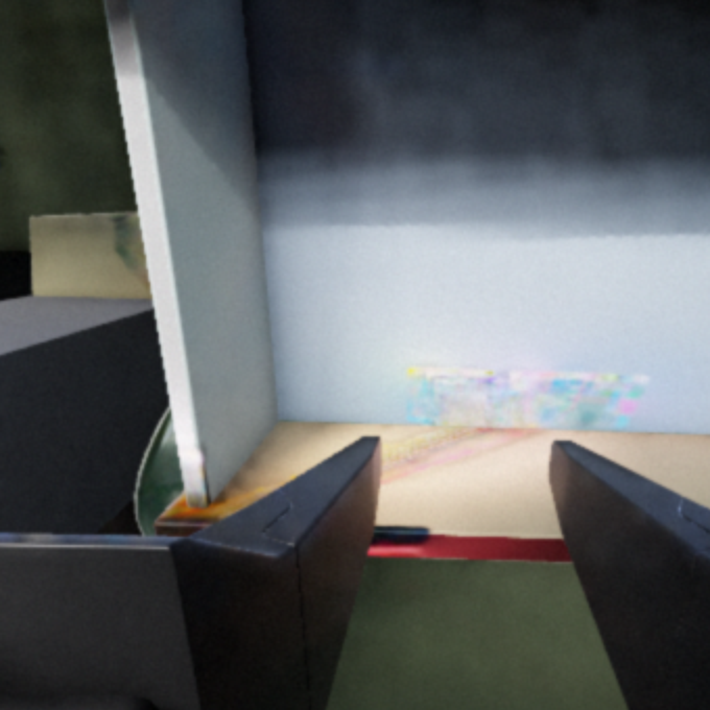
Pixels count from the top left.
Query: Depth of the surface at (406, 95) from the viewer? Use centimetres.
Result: Depth: 24.0 centimetres.
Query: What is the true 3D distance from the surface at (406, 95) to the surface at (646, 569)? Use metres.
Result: Approximately 0.247 metres.
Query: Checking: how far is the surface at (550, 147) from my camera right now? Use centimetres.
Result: It's about 23.0 centimetres away.
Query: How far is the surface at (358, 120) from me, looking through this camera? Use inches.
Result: The camera is 9.8 inches from the surface at (358, 120).
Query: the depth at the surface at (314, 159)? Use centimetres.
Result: It's roughly 25.9 centimetres from the lens.
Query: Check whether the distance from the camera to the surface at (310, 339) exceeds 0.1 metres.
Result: yep
